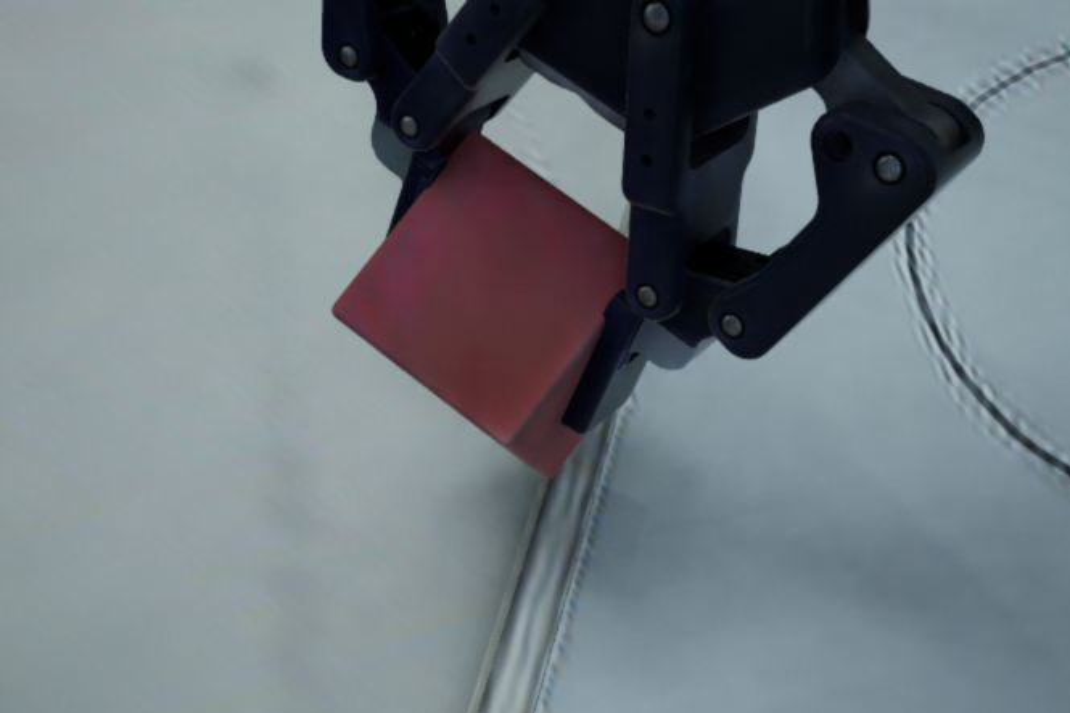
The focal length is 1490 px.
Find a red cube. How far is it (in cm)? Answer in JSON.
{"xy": [507, 255], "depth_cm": 31.2}
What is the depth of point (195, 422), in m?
0.393
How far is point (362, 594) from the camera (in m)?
0.361
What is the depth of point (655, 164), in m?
0.276
